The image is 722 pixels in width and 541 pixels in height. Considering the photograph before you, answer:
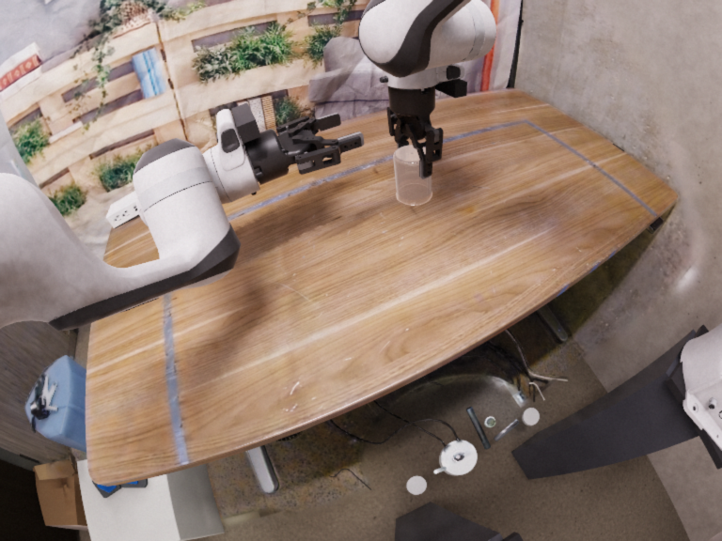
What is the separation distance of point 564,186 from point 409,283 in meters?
0.456

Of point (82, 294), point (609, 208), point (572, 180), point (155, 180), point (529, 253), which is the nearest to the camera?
point (82, 294)

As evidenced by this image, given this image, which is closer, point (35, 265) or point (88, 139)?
point (35, 265)

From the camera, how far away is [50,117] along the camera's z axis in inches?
17.89

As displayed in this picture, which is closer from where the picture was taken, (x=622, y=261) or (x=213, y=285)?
(x=213, y=285)

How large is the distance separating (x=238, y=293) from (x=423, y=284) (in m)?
0.306

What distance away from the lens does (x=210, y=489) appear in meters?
0.975

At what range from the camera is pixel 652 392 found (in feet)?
1.153

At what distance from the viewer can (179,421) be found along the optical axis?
37.5cm

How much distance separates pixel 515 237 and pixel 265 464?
3.808ft

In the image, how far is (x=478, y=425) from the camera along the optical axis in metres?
0.750

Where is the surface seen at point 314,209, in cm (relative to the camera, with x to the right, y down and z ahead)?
(-9.3, -12.1, 62.4)

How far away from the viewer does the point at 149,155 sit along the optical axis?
0.283 m

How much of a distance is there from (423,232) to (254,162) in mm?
309

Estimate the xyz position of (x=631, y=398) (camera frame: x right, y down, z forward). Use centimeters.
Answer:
(49.9, 23.7, 40.4)

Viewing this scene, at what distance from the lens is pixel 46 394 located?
0.803 metres

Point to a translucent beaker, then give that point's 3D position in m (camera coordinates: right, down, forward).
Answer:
[404, 178], at (0.078, -0.164, 0.549)

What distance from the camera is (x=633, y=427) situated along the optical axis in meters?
0.404
